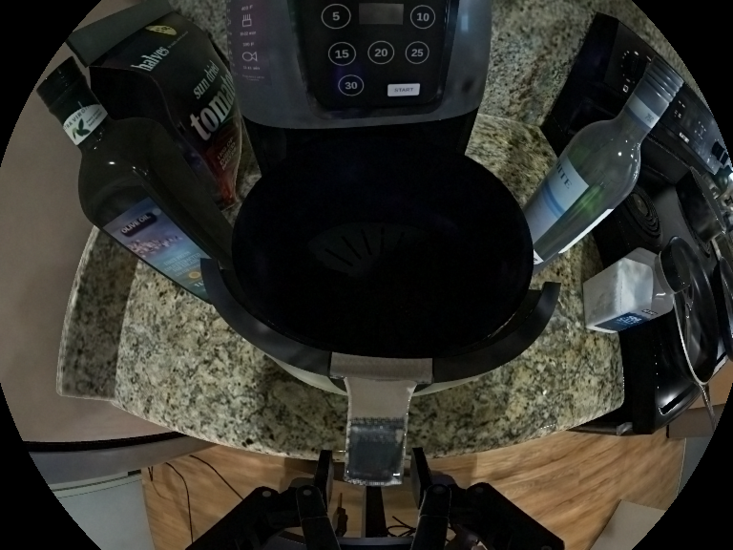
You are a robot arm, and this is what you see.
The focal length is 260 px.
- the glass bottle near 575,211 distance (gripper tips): 0.262 m
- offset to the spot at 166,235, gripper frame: 0.163 m left; 0.148 m up; 0.022 m forward
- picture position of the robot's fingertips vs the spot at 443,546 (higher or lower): higher
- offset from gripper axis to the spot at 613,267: 0.324 m right; 0.130 m up
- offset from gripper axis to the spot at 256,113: 0.094 m left; 0.250 m up
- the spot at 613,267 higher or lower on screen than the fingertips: higher
